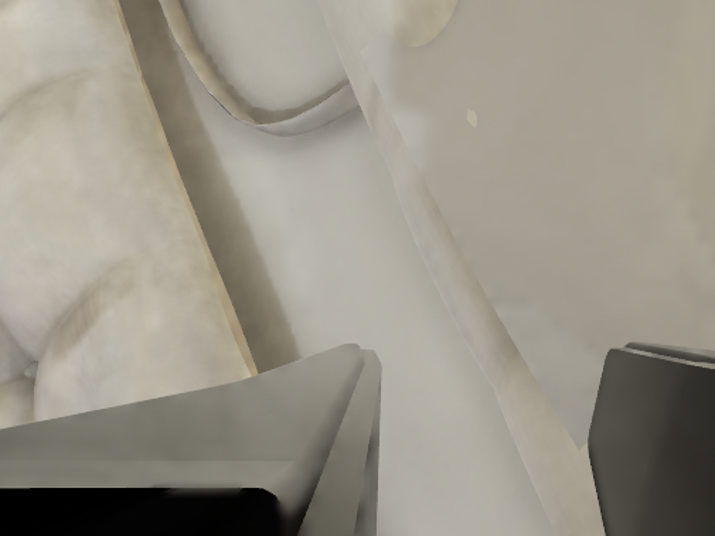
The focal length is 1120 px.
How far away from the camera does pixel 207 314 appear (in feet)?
1.00

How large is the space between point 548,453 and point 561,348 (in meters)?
0.03

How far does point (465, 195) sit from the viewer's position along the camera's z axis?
0.25 metres

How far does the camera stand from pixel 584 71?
228mm

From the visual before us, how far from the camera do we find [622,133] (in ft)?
0.72

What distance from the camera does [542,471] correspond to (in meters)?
0.24

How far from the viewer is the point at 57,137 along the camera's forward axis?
331 mm

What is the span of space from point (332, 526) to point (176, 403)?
0.73 inches

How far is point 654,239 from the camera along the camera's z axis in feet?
0.70

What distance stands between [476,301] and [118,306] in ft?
0.36

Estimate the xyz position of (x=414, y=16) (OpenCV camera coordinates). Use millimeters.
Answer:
(13, -59, 263)

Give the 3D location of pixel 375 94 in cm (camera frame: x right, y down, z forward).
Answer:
(0.5, -4.3, 28.0)

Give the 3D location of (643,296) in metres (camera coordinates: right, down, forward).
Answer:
(0.054, 0.005, 0.214)

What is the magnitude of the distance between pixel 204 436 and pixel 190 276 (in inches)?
11.21

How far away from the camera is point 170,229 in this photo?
31.9cm

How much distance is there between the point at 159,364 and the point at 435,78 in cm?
10.7

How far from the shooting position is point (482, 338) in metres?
0.26
